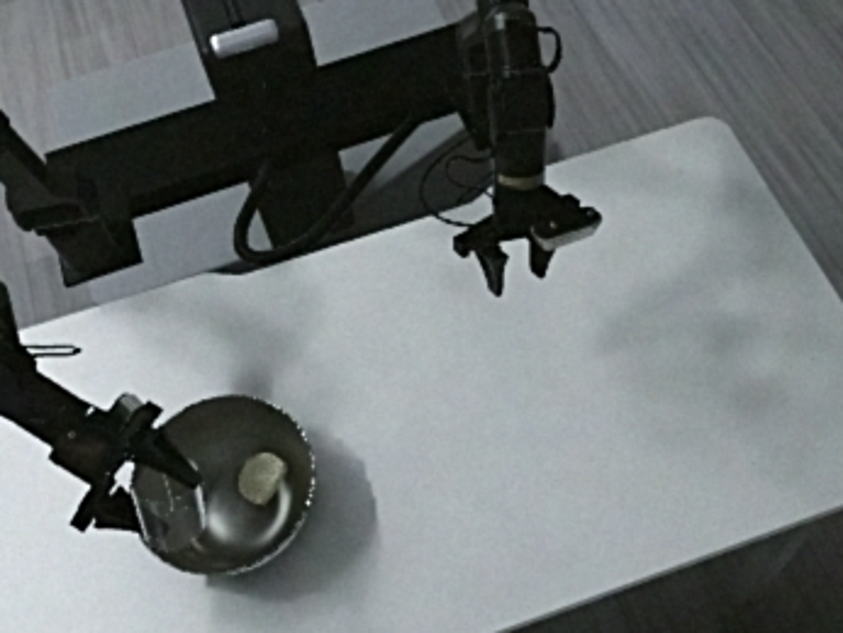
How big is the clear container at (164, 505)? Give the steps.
Real size ≈ 7.1 cm
Edges: (158, 549), (176, 482)
Size in pixels = sqrt((176 - 158)^2 + (549 - 482)^2) = 69 px
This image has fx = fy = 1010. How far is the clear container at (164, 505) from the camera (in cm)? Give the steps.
Distance = focal length * real size / size in pixels = 1010 * 7.1 / 69 = 103.9 cm
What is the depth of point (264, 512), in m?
1.24
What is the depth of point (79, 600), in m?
1.21
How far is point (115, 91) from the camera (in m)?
2.21
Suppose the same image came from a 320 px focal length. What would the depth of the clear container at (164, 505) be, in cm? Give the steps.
Distance = focal length * real size / size in pixels = 320 * 7.1 / 69 = 32.9 cm
